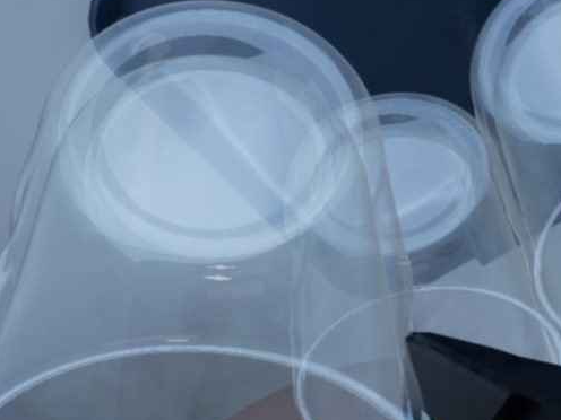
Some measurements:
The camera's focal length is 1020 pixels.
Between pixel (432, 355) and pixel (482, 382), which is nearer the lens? Pixel (482, 382).
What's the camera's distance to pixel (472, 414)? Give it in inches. About 4.4 inches.
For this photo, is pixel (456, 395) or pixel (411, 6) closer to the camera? Pixel (456, 395).
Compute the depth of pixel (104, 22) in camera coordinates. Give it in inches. About 11.2 inches.
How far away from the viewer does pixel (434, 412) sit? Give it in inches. About 5.0 inches.
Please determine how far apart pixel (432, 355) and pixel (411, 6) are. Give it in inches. About 7.1 inches.
